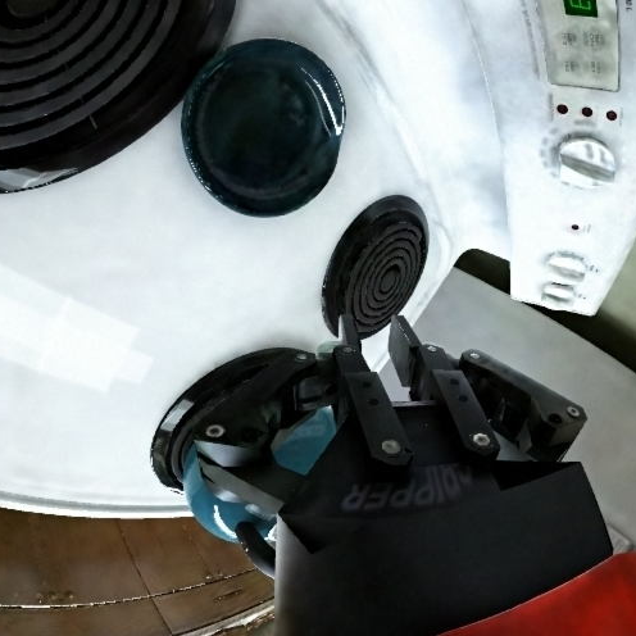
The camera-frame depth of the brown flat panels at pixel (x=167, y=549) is 119.1 cm.
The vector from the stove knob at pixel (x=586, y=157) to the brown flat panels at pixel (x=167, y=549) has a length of 189.1 cm.
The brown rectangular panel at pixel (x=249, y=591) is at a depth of 124.1 cm.
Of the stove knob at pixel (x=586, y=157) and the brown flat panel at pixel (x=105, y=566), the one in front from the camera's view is the stove knob.
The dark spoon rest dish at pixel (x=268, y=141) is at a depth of 20.5 cm.
